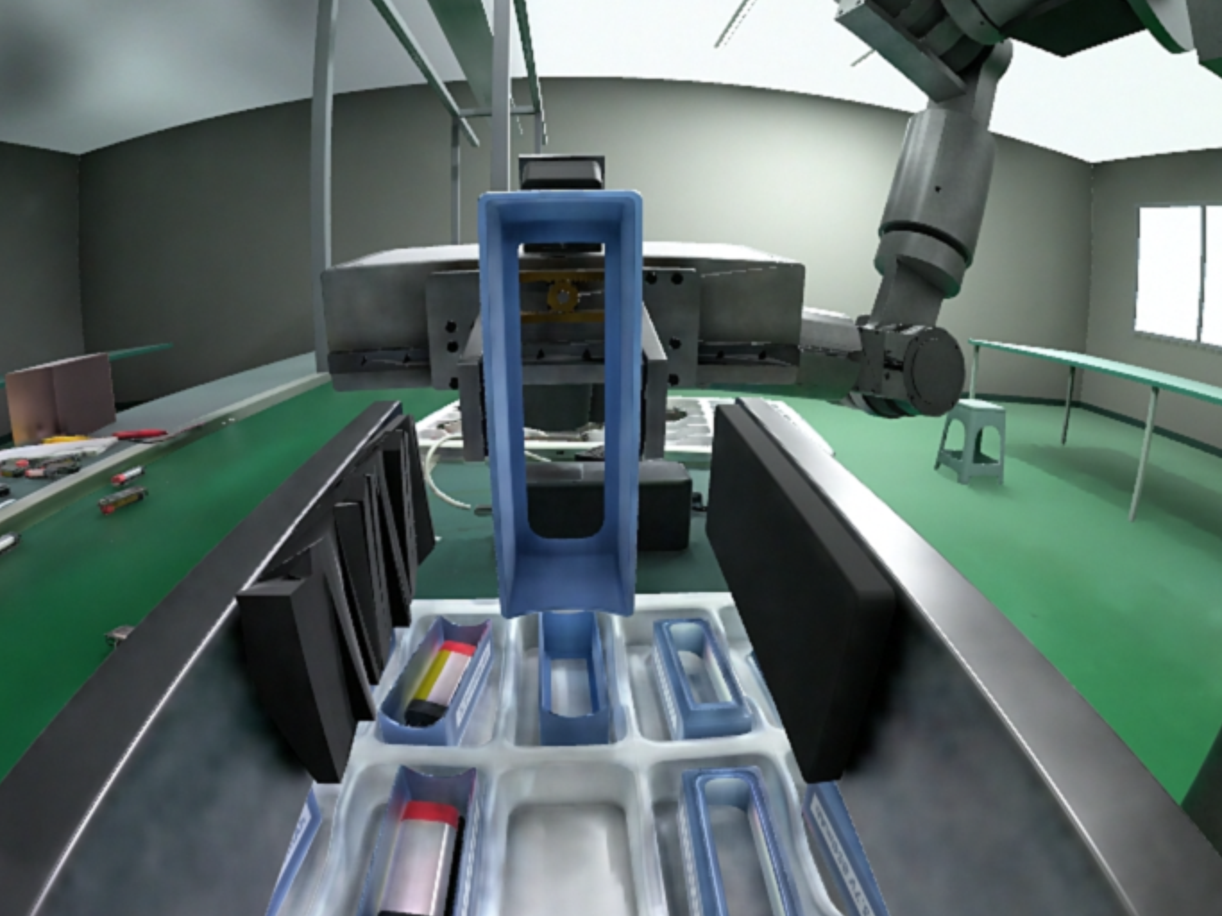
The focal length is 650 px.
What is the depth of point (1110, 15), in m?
0.29
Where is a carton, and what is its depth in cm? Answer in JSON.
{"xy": [67, 392], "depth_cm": 80.0}
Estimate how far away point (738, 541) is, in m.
0.07
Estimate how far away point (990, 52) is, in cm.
45.7
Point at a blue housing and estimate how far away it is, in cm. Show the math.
Location: (526, 580)
Opposite edges: (560, 189), (560, 610)
Span in the image = 610 - 189 = 421 px
Actual span: about 8.4 cm
Distance = focal length * actual span / span in the image = 650 * 8.4 / 421 = 13.0 cm
